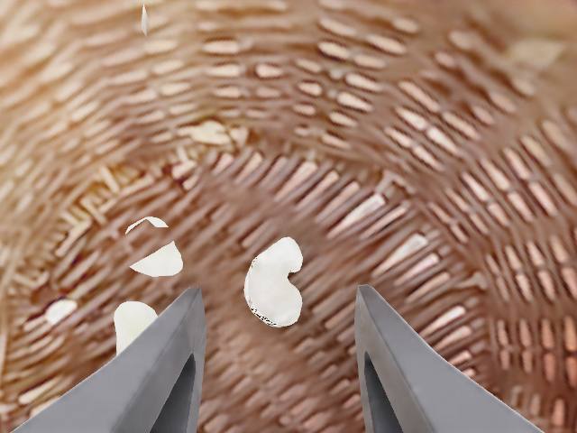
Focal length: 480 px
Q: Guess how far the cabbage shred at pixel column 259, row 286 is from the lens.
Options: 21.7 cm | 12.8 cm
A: 12.8 cm
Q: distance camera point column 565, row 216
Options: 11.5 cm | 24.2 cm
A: 11.5 cm
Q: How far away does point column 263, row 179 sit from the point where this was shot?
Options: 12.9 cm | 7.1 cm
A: 12.9 cm
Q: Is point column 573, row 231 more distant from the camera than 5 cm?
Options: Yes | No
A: Yes
